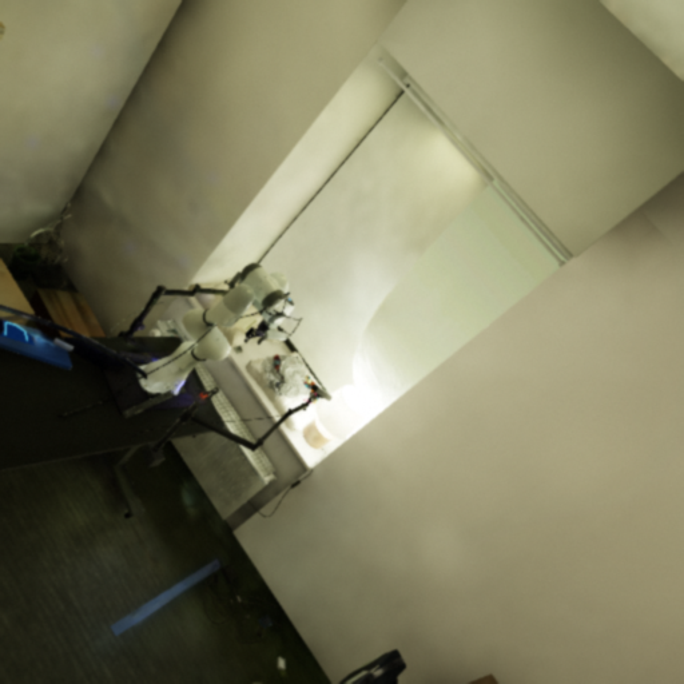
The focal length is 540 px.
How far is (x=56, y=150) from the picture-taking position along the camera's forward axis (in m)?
3.073

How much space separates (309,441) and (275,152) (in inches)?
58.63

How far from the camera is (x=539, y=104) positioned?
205.8cm

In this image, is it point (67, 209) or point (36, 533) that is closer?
point (36, 533)

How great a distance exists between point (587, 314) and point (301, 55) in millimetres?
1714

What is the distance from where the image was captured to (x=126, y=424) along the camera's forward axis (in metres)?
2.235

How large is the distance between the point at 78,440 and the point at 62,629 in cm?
90.2

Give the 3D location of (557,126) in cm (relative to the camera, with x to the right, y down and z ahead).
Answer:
(80.8, -80.8, 203.8)

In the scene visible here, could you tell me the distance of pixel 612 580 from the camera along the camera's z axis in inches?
86.44

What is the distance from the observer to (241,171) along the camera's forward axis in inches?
109.27

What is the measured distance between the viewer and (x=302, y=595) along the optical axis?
9.812ft

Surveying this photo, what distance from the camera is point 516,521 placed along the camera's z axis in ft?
7.711

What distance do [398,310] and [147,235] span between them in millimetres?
1585

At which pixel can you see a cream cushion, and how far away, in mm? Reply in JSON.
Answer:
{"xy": [283, 402], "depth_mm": 2911}

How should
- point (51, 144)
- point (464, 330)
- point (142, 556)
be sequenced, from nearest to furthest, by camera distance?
point (464, 330) < point (142, 556) < point (51, 144)

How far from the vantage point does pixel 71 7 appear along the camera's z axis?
8.123ft

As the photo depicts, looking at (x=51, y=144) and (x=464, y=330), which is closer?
(x=464, y=330)

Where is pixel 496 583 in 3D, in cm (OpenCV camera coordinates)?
(69.1, 108.0, 243.7)
